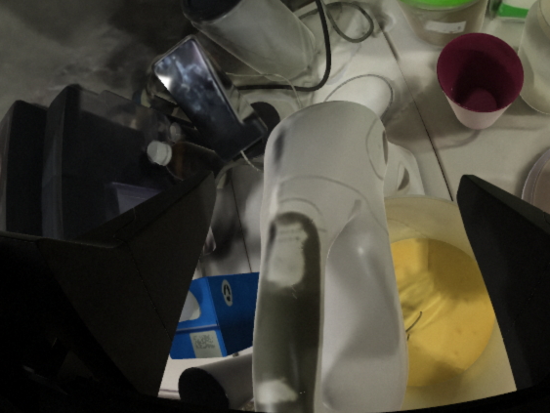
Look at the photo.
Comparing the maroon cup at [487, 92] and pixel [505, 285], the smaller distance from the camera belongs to pixel [505, 285].
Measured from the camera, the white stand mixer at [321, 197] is 17.0 cm away.
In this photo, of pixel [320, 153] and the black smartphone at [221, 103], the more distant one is the black smartphone at [221, 103].
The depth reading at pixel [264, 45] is 40.3 cm.
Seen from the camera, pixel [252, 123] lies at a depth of 44.6 cm.
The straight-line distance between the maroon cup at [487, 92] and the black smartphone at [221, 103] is 34.5 cm.
